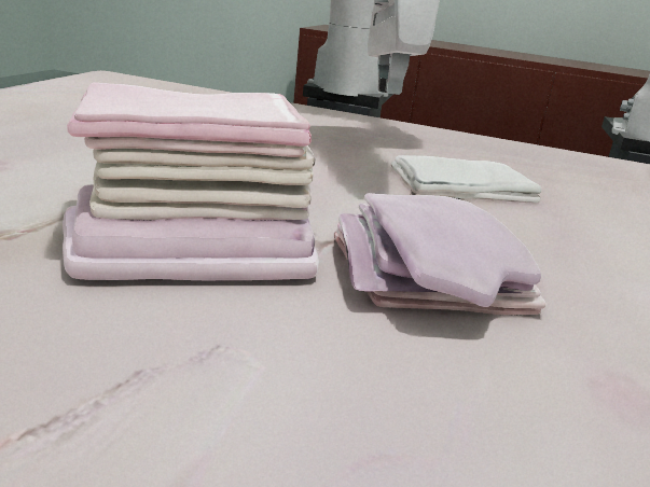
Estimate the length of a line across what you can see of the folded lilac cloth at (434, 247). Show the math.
Physical size ≈ 16.4 cm
Opposite edges: (342, 235), (535, 260)
Size in the image = √((535 − 342)² + (260 − 235)²) = 195 px
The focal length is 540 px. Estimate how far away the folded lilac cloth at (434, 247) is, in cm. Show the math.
Distance from the camera = focal length × physical size ÷ size in the image = 540 × 16.4 ÷ 195 = 45.4 cm
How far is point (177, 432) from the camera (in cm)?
30.1
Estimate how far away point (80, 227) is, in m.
0.419
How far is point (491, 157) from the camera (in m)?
0.891
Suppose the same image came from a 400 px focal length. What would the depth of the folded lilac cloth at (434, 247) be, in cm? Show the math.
Distance from the camera = focal length × physical size ÷ size in the image = 400 × 16.4 ÷ 195 = 33.6 cm
